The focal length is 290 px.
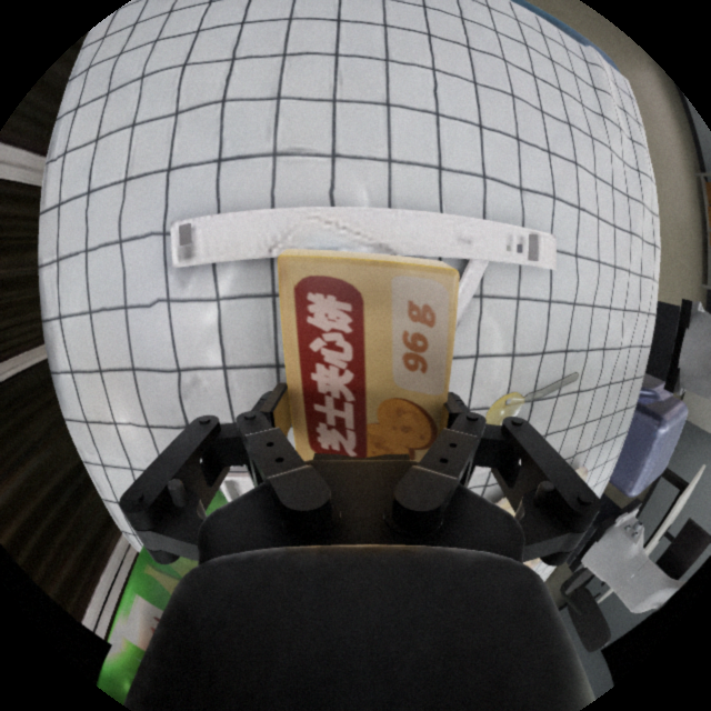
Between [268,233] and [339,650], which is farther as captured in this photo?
[268,233]

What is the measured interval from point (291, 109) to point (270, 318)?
5.79 inches

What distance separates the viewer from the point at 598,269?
211mm

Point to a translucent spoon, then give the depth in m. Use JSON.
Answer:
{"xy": [497, 408], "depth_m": 0.226}

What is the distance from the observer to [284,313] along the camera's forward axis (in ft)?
0.428

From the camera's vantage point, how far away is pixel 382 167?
0.544 feet

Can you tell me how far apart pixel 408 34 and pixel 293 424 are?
1.010 ft

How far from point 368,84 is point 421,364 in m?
0.200

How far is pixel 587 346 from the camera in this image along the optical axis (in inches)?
9.31

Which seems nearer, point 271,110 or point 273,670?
point 273,670

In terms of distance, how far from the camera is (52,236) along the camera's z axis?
0.421 feet

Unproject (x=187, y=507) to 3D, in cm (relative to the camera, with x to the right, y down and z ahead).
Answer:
(-5.0, 4.5, 6.7)

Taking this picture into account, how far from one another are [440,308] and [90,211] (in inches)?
9.91

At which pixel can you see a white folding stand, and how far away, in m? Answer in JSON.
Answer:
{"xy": [246, 238], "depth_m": 0.152}

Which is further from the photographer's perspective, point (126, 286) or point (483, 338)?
point (483, 338)

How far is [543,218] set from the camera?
19.0cm

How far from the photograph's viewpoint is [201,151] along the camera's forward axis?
141 mm

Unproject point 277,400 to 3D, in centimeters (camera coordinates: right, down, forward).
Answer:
(-3.6, 2.0, 12.7)

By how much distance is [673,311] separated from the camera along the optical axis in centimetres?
28.5
